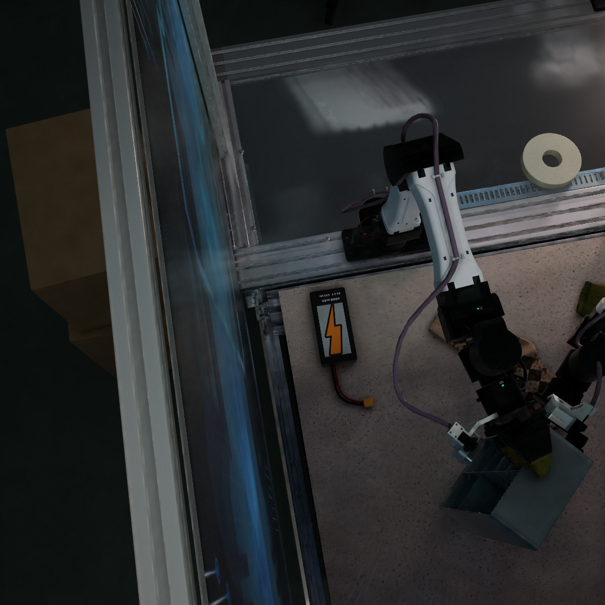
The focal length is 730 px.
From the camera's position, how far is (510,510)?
1.00 meters

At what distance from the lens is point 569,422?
3.626ft

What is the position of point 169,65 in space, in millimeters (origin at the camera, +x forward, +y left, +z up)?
(804, 148, 262)

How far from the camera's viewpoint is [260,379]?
7.220 feet

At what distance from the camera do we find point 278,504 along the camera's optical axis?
2.08 metres

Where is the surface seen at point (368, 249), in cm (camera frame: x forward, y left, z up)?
(148.1, -13.4, 10.9)

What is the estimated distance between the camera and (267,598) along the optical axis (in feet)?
2.78

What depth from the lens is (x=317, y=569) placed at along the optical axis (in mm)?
1361

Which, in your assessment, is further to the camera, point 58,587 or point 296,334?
point 58,587

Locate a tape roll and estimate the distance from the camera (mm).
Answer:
[543,148], 1544 mm

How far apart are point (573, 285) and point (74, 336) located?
117.3 centimetres

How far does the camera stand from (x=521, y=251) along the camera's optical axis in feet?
4.91

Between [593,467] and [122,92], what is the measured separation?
1.15 metres

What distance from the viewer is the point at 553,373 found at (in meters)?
1.41

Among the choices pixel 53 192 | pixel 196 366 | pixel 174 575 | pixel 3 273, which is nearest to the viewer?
pixel 174 575

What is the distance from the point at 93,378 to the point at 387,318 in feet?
3.69

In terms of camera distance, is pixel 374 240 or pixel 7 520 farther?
pixel 7 520

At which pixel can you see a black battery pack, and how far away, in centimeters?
(334, 299), 144.4 centimeters

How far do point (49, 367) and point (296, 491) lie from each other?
1.14 m
